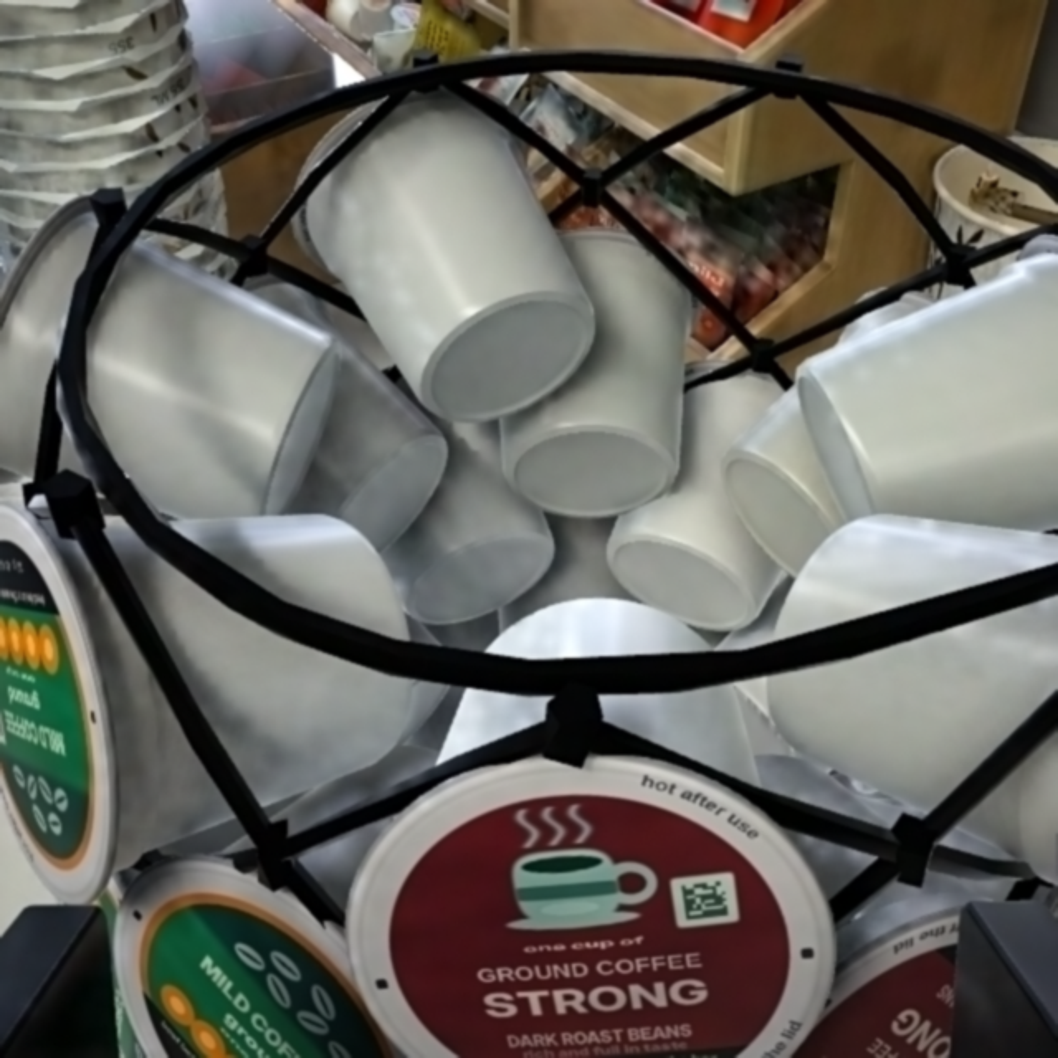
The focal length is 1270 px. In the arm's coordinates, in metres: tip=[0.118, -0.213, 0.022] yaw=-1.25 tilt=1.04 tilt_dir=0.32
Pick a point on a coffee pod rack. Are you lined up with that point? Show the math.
Coffee pod rack: at (278, 853)
Spot straight below the gripper: (535, 1050)
Gap right in the image: about -0.027 m
Gap up in the image: about 0.010 m
Image right, in the arm's axes = (cos(yaw), sin(yaw)) = (cos(-1.25), sin(-1.25)) = (0.315, -0.949)
Image up, in the arm's axes = (-sin(yaw), cos(yaw)) = (0.949, 0.315)
Move = gap right * image right + gap up * image up = -0.027 * (0.315, -0.949) + 0.010 * (0.949, 0.315) = (0.001, 0.029) m
Target = tip + move = (0.118, -0.213) + (0.001, 0.029) = (0.119, -0.184) m
Length of the move = sqrt(0.001^2 + 0.029^2) = 0.029 m
Lined up (within 0.02 m)? 0.029 >= 0.02, so no
